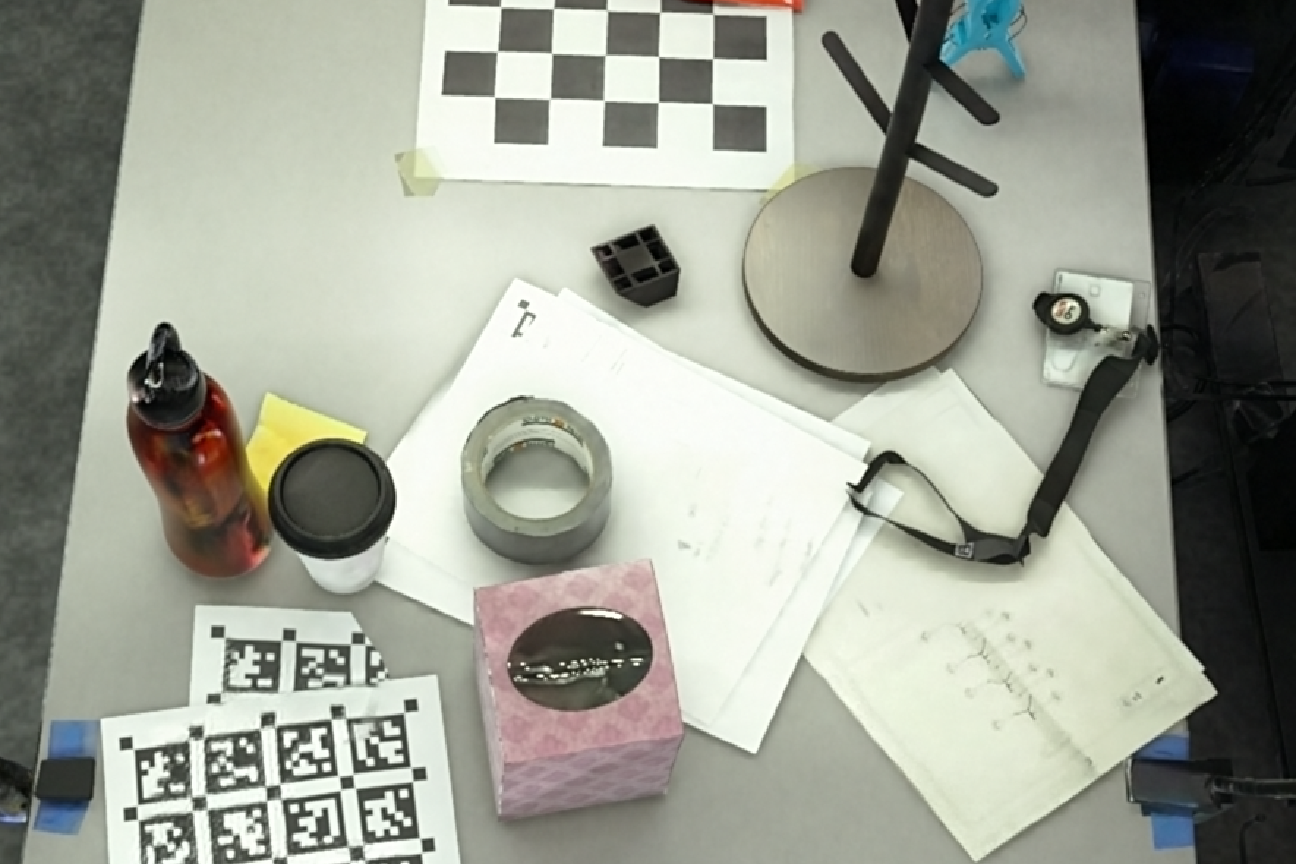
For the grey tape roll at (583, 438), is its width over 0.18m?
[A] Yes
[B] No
B
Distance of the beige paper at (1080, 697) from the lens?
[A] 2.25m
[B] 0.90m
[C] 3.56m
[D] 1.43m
D
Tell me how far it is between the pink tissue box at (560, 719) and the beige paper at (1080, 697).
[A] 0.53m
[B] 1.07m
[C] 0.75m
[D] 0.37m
D
